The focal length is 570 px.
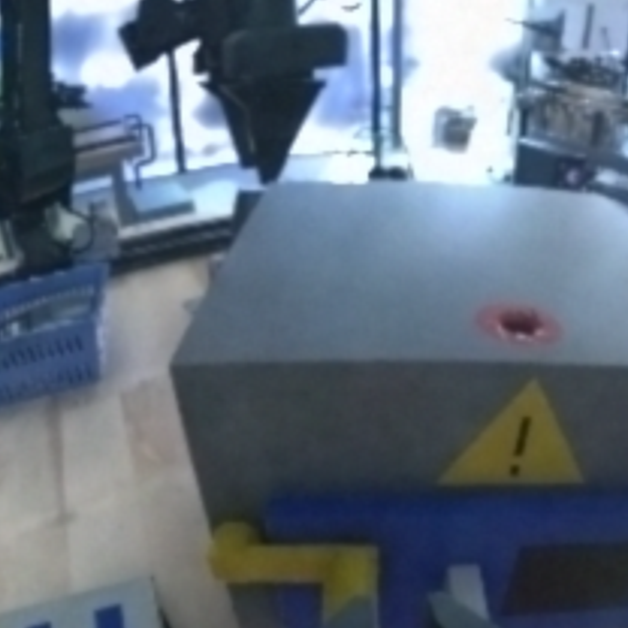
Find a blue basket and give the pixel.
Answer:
(92,339)

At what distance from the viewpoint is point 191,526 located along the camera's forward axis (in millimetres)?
273

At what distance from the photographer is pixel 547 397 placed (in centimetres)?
12.0

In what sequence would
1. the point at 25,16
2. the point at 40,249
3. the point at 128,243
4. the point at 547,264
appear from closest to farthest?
1. the point at 547,264
2. the point at 25,16
3. the point at 40,249
4. the point at 128,243

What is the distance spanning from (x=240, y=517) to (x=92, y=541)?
16.9cm

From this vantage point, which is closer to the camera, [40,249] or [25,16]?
[25,16]

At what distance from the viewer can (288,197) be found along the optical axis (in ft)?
0.791

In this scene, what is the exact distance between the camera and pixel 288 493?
13.8 centimetres

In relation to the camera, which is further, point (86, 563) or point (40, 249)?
point (40, 249)

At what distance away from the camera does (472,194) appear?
242mm

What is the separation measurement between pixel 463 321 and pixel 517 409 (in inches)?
0.97

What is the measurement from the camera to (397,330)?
0.130 metres

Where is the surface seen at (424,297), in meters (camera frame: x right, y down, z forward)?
(0.028, -0.005, 0.146)

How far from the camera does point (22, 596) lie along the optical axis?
0.235m

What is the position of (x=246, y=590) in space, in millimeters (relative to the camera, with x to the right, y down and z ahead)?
(-22, 82, 158)

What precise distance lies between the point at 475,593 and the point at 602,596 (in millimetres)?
50

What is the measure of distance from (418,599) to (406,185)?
17.7 cm

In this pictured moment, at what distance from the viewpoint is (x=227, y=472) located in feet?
0.446
